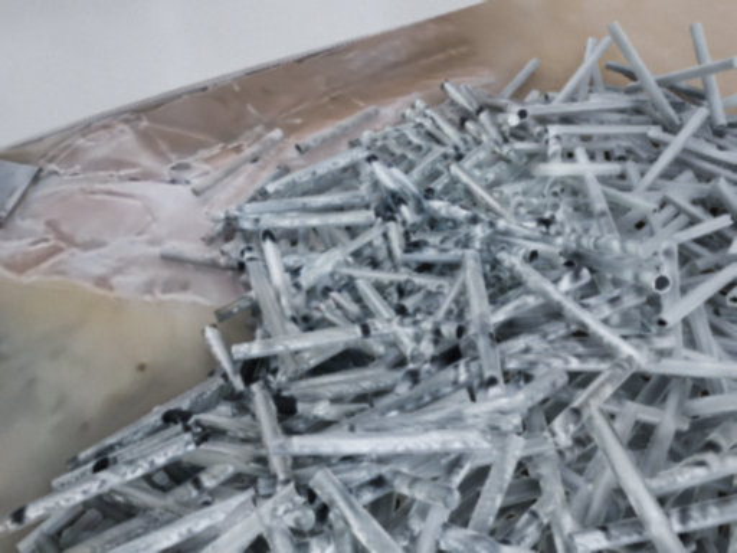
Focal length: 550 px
Q1. Which is further off, the surface at x=409, y=187 or the silver tube seen at x=173, y=451? Answer in a sentence.
A1. I think the surface at x=409, y=187.

Q2. From where the camera stands, is the surface at x=297, y=258 or the surface at x=314, y=550 closer? Answer in a sentence.
A2. The surface at x=314, y=550 sits closer.

Q3. Please determine how far apart the surface at x=585, y=473 and the silver tube seen at x=173, y=451 are. Tell me briefly.
A3. About 73 millimeters apart.

Q4. If I'm looking through this camera, how far away is the surface at x=651, y=470? Answer in a sentence.
A4. The surface at x=651, y=470 sits about 99 millimeters away.

